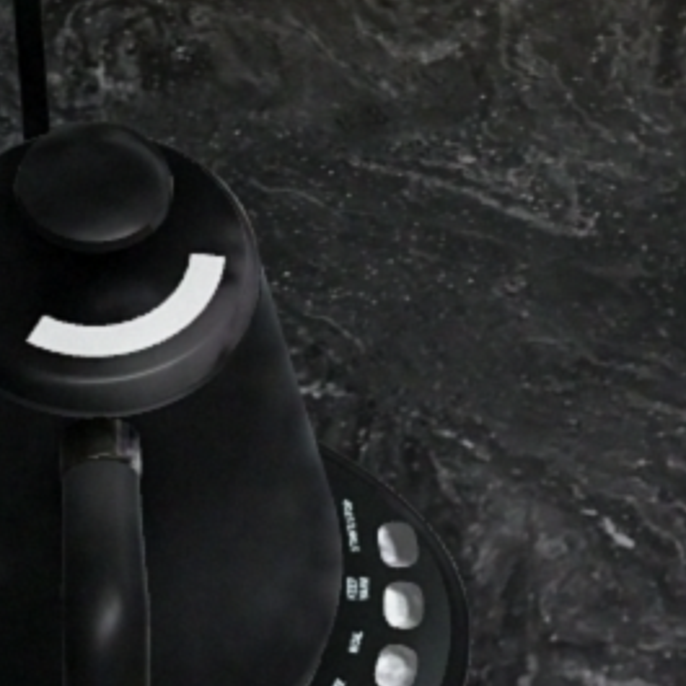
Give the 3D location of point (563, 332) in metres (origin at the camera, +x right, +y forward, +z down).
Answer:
(0.073, 0.809, -0.003)

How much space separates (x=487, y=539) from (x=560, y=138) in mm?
167

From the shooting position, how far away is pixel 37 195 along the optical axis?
1.777 feet

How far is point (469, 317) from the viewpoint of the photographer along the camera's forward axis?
0.810 m

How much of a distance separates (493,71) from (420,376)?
13.6cm

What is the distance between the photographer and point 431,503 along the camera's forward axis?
0.767 m

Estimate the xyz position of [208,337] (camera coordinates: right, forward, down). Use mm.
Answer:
(-31, 559, -1)

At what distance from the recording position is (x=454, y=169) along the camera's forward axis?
0.845m

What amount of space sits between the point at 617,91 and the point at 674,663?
22.8cm

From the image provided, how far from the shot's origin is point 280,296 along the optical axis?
80.8cm

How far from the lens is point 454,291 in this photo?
0.815m

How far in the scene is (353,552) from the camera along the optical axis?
2.367 feet

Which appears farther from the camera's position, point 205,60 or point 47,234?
point 205,60

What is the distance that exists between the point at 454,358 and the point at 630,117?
0.411ft

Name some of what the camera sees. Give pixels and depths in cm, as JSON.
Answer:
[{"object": "black electric kettle", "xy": [84, 638], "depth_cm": 53.5}, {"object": "kettle lid", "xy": [164, 270], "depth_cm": 56.7}]

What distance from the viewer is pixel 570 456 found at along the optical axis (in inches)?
30.78
